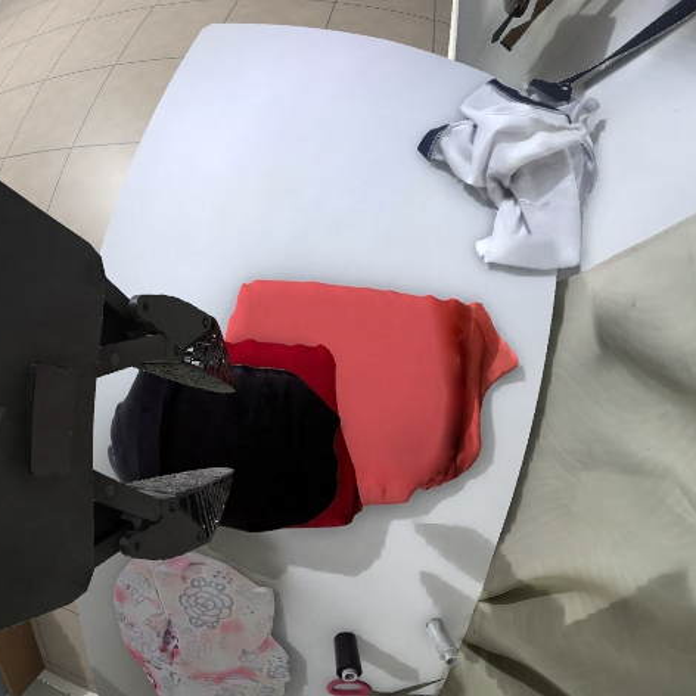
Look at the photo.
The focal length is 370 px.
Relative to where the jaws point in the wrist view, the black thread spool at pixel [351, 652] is eight inches down.
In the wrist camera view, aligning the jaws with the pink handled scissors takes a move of one inch right and twelve inches down.
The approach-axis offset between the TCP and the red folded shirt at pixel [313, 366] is three inches.
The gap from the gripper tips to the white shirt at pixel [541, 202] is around fourteen inches.
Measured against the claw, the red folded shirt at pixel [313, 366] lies right.
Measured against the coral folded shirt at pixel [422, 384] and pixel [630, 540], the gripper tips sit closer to the coral folded shirt at pixel [422, 384].
